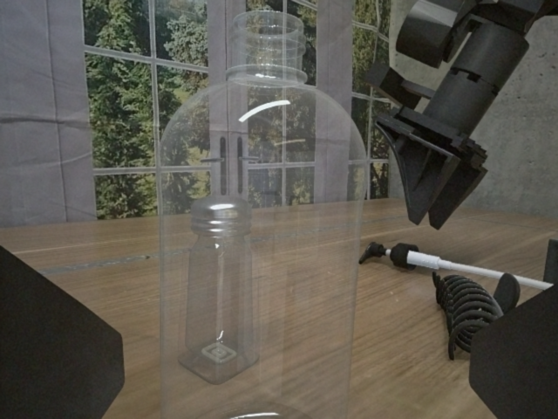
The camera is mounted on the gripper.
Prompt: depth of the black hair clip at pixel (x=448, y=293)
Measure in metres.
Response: about 0.279 m

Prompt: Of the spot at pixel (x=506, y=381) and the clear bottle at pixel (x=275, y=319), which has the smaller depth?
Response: the spot at pixel (x=506, y=381)

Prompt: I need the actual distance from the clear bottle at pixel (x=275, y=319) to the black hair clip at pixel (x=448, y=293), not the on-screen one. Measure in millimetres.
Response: about 226 mm

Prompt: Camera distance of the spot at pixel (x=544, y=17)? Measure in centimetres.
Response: about 90.8 cm

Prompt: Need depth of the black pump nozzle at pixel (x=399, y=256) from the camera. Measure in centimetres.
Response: about 41.6 cm

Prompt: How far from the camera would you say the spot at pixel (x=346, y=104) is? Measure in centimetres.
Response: about 106.6 cm

